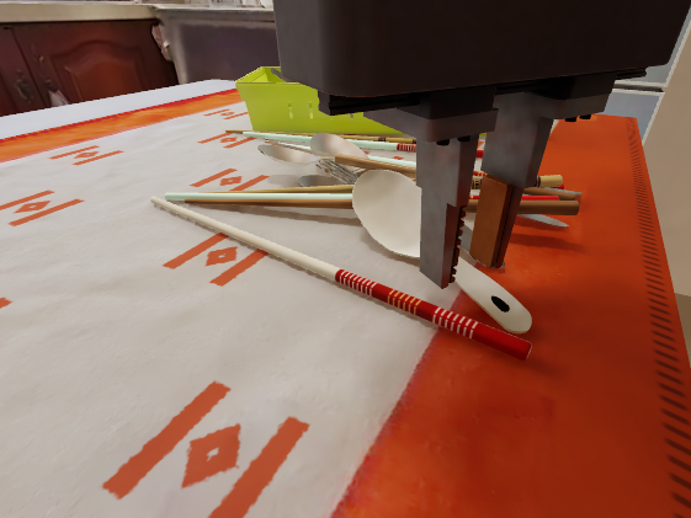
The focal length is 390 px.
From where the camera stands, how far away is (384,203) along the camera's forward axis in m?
0.229

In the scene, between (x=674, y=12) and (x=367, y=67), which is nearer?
(x=367, y=67)

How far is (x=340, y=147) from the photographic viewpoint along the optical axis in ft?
1.116

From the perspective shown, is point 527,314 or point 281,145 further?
point 281,145

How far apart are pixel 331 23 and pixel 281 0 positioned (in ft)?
0.086

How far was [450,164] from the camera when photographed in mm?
134

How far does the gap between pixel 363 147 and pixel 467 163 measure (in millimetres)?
250

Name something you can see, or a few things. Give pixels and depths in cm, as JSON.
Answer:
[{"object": "brown wooden chopstick", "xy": [330, 204], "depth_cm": 24.0}, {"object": "steel spoon", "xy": [286, 159], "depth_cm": 30.9}]

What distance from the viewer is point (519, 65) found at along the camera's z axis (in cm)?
10.9

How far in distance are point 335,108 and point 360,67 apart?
0.013 m

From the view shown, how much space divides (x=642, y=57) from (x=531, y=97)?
0.036 meters

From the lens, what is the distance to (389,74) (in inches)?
3.66

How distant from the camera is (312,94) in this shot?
398 millimetres

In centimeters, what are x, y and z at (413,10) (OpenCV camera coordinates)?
(1.5, -5.1, 8.9)

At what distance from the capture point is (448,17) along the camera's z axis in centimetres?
9.4

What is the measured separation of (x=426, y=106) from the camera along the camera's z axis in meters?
0.108

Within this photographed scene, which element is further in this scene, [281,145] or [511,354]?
[281,145]

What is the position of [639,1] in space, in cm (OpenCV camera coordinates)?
(8.8, -7.4, 11.9)
